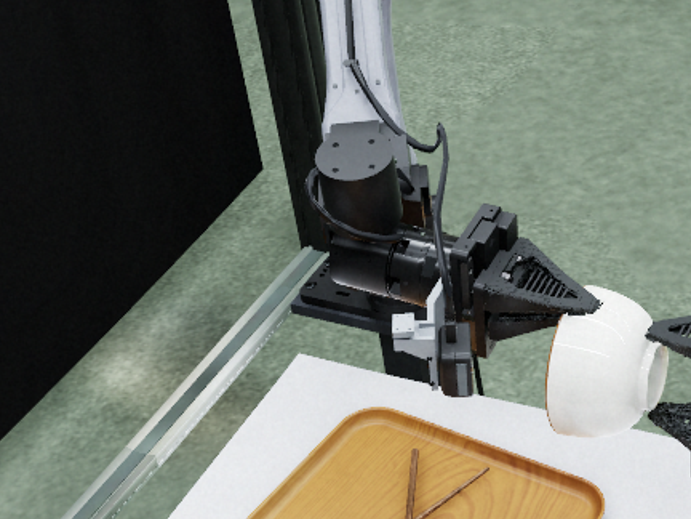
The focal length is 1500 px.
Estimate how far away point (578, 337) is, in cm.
107.9
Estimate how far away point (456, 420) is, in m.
1.346
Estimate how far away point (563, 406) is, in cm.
108.7
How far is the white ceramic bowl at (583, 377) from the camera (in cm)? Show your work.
True span ~ 10.7 cm
Edges: (593, 437), (621, 295)
Apparent span = sqrt((621 - 593)**2 + (437 - 295)**2) = 145 px
Depth = focal length * true span / apparent span = 1500 * 10.7 / 145 = 110.7 cm
